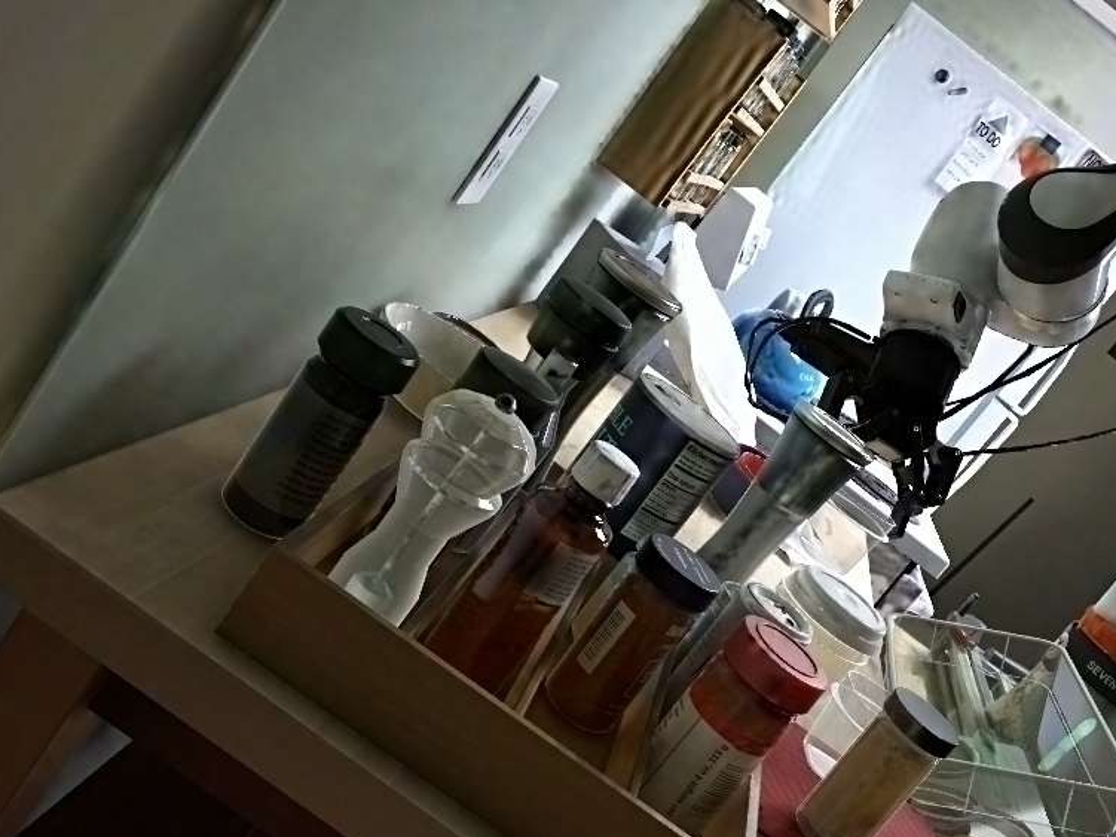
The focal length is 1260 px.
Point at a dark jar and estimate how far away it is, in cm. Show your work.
Pixel: (333, 412)
Edges: (249, 529), (387, 322)
Size in pixels = sqrt((387 - 249)^2 + (529 - 322)^2) = 249 px
Physical size ≈ 12.8 cm
Depth = focal length * physical size / size in pixels = 1260 * 12.8 / 249 = 64.8 cm
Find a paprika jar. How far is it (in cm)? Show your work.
Pixel: (605, 657)
Edges: (563, 715), (693, 552)
Size in pixels = sqrt((693 - 563)^2 + (715 - 552)^2) = 208 px
Physical size ≈ 11.2 cm
Depth = focal length * physical size / size in pixels = 1260 * 11.2 / 208 = 67.8 cm
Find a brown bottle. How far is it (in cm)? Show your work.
Pixel: (535, 543)
Edges: (489, 553), (561, 606)
Size in pixels = sqrt((561 - 489)^2 + (606 - 553)^2) = 89 px
Physical size ≈ 4.5 cm
Depth = focal length * physical size / size in pixels = 1260 * 4.5 / 89 = 63.7 cm
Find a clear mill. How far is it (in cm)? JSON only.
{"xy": [431, 507], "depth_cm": 59.3}
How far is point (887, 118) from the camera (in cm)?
275.2
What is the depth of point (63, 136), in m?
0.483
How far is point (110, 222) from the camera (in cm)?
49.0
